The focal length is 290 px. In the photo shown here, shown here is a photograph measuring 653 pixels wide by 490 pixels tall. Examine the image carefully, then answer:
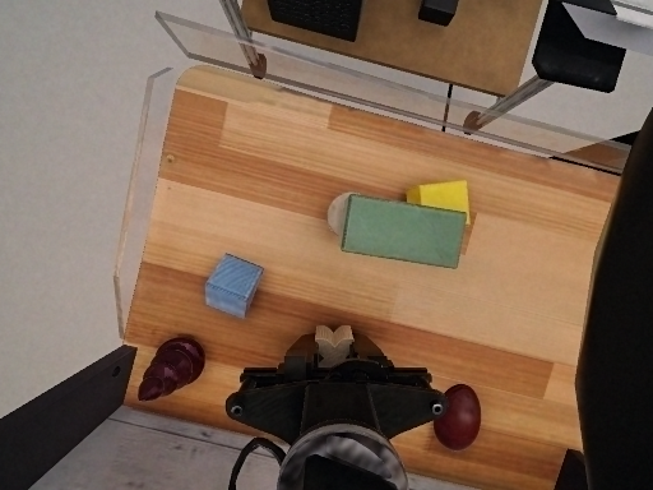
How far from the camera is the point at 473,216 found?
208 millimetres

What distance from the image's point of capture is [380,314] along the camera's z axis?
0.212m

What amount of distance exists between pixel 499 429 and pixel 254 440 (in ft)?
0.662

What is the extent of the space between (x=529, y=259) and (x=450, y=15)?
521 mm

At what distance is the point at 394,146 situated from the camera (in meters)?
0.204

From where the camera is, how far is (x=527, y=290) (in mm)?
212

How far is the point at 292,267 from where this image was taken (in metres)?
0.209

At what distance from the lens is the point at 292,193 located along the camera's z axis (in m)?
0.205

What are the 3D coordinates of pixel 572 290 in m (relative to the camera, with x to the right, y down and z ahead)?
(0.177, 0.033, 0.212)

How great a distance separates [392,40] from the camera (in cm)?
55.1

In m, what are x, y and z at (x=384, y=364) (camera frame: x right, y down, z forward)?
(0.029, 0.060, 0.149)

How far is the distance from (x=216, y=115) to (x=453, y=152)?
0.542ft

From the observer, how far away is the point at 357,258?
0.209 meters

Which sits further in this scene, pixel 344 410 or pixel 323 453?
pixel 344 410

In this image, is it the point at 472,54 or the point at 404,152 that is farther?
the point at 472,54

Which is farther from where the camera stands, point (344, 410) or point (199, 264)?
point (199, 264)

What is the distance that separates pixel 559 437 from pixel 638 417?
0.953 ft
